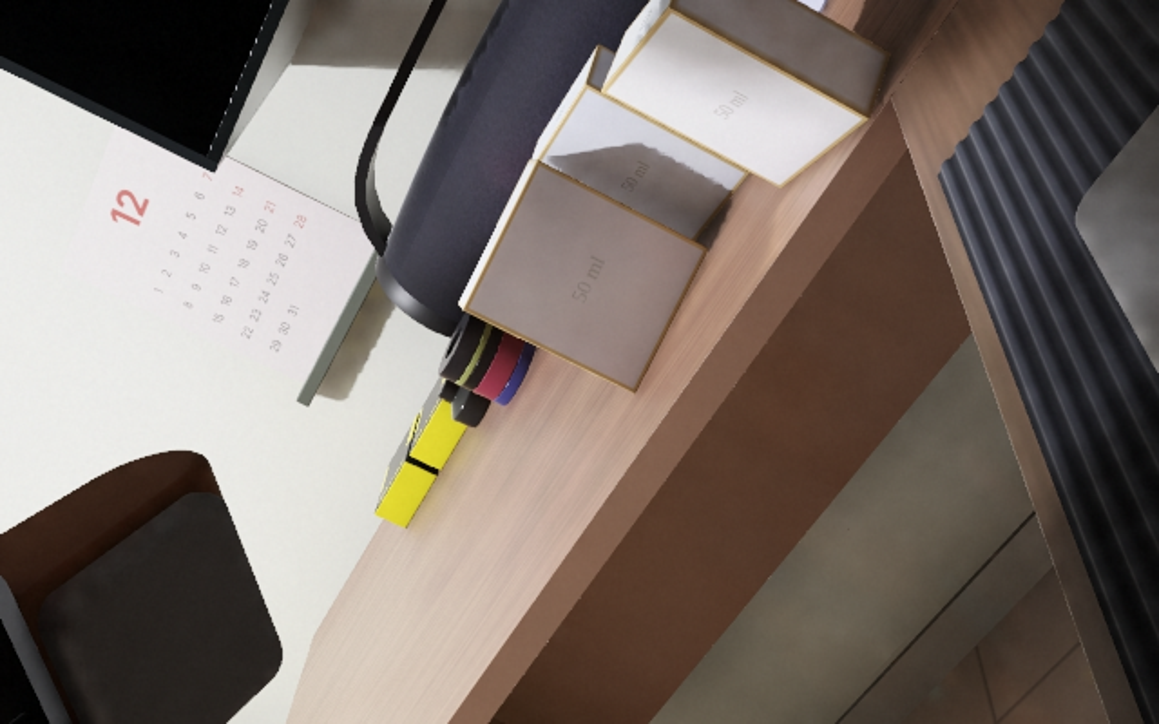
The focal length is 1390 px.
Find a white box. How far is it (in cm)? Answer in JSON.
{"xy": [819, 71], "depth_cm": 73.0}
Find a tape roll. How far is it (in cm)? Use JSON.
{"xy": [507, 357], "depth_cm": 131.1}
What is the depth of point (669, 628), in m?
1.797
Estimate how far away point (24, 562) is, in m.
0.134
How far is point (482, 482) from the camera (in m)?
1.275
